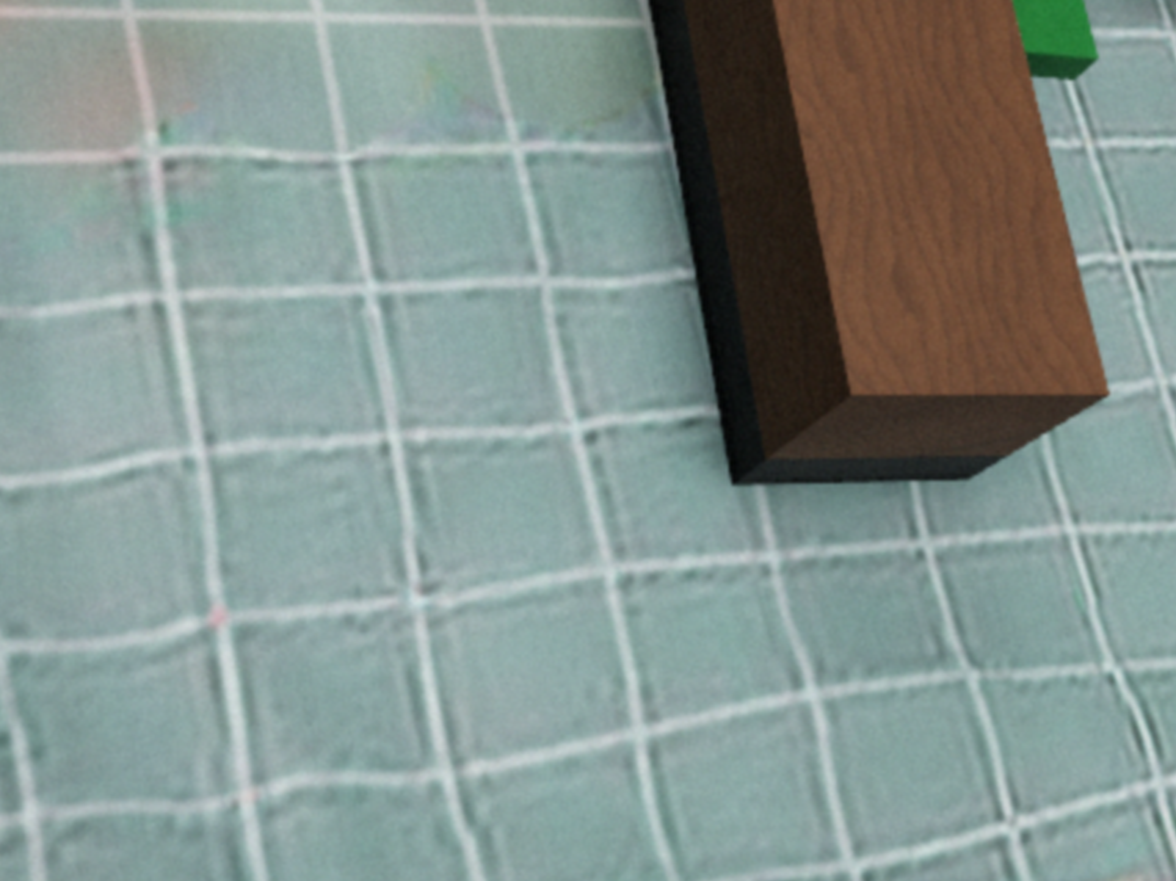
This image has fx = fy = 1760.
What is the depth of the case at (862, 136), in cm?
45.7
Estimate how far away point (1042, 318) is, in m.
0.423
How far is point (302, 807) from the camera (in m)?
0.379
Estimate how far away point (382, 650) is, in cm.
39.9
